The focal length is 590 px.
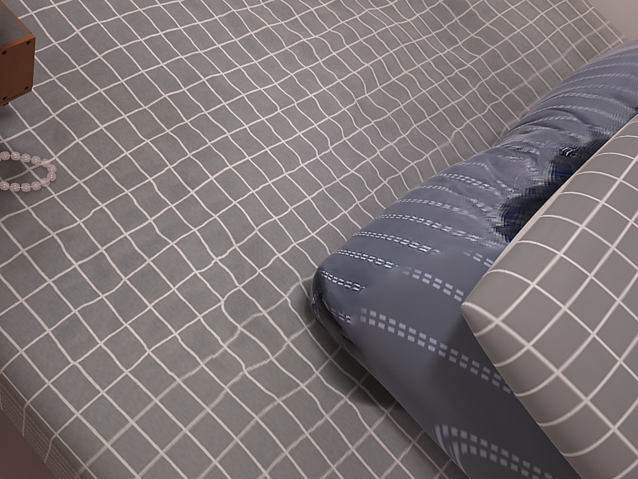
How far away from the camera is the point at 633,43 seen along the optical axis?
110.8 cm

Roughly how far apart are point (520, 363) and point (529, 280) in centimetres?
8.2

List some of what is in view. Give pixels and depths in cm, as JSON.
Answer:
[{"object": "pale pink bead bracelet", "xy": [45, 183], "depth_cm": 74.6}]

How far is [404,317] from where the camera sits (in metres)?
0.681

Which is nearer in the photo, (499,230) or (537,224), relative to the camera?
(537,224)

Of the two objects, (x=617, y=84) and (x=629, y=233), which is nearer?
(x=629, y=233)

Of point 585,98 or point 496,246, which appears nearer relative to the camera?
point 496,246

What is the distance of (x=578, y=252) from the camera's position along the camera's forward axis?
23.95 inches

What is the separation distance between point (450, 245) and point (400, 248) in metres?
0.058

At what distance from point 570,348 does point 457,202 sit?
244mm

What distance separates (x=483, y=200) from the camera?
74.4 cm

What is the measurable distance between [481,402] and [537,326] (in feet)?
0.488

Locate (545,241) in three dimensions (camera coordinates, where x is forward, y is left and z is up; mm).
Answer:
(617, -236, -2)

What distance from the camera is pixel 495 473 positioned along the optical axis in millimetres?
694

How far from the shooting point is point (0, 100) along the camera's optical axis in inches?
24.64

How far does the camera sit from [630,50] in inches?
39.71

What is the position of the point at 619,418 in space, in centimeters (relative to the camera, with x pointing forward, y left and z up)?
(54.9, -27.9, -16.6)

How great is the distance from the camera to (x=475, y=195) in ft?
2.463
